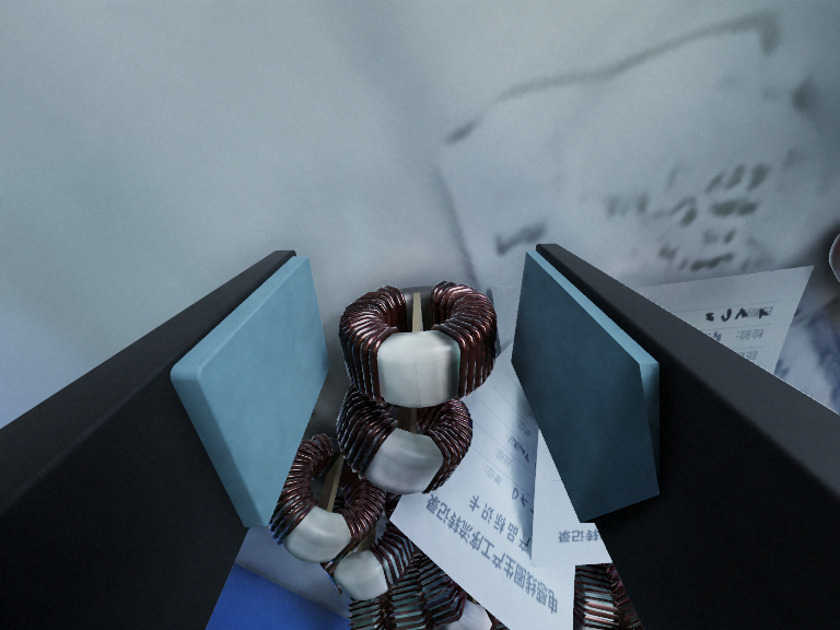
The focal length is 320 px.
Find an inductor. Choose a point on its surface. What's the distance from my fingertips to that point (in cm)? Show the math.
Where the fingertips would meet: at (417, 313), depth ~ 7.3 cm
Inductor: at (407, 335), depth ~ 6.4 cm
Ahead = object depth - fingertip depth = 6.4 - 7.3 = -0.9 cm
Right of the fingertips ~ -0.2 cm
Down from the fingertips ~ 0.4 cm
Total distance = sqrt(ahead**2 + right**2 + down**2) = sqrt((-0.9)**2 + (-0.2)**2 + 0.4**2) = 1.0 cm
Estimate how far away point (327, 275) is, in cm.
9.1
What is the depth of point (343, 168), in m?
0.08
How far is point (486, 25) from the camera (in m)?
0.07
